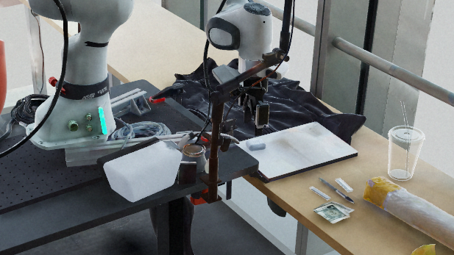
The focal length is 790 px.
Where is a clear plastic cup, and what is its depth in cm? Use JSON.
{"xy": [399, 164], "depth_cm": 207.5}
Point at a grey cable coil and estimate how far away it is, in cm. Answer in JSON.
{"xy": [132, 127], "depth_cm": 204.3}
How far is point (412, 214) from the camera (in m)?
1.887
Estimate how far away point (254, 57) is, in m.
2.032
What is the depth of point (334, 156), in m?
2.187
